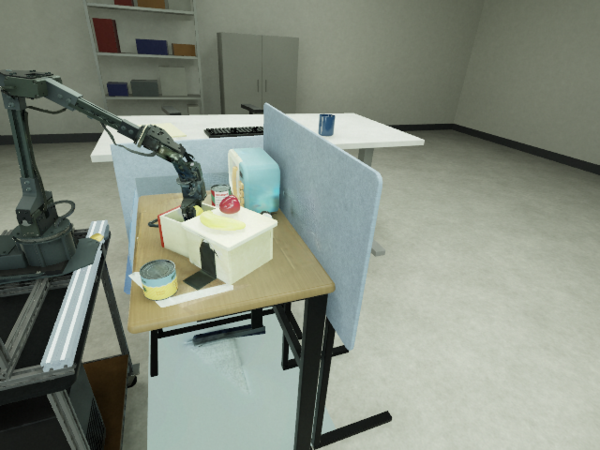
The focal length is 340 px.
* **camera depth of the drawer box at (212,248) (m):** 0.7
* **the yellow toy banana at (216,219) z distance from camera (m):** 0.7
* **the mug at (328,130) camera distance (m):** 1.7
